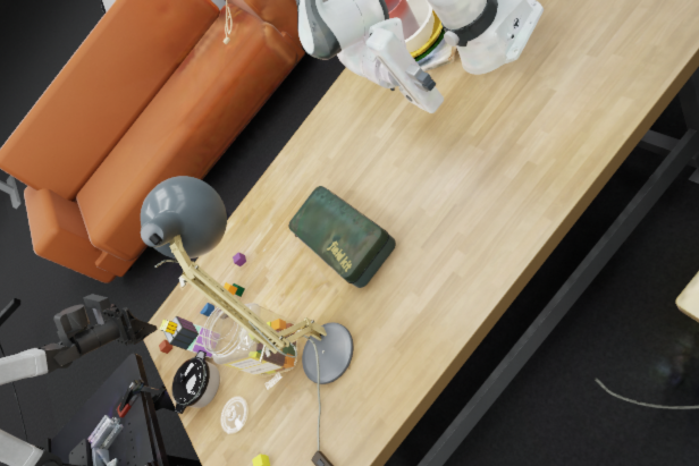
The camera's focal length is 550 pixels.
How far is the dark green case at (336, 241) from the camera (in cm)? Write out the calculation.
Real span ~ 13.9 cm
Opposite edges: (323, 259), (359, 212)
Apparent span = sqrt((359 - 323)**2 + (259 - 212)**2) = 59 px
Distance from the camera = focal length * real span / apparent span = 550 * 13.9 / 59 = 129.6 cm
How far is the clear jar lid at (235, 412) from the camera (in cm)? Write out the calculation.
Real span ~ 8.8 cm
Opposite edges: (225, 432), (243, 398)
Apparent span = sqrt((243 - 225)**2 + (432 - 398)**2) = 38 px
Distance from the camera = focal length * real span / apparent span = 550 * 8.8 / 38 = 127.4 cm
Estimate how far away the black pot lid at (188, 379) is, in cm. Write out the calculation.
Real span ~ 11.5 cm
Opposite edges: (177, 402), (199, 359)
Apparent span = sqrt((199 - 177)**2 + (402 - 359)**2) = 48 px
Distance from the camera = focal length * real span / apparent span = 550 * 11.5 / 48 = 131.8 cm
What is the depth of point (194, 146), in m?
2.934
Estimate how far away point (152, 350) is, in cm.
164.5
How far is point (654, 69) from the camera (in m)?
1.071
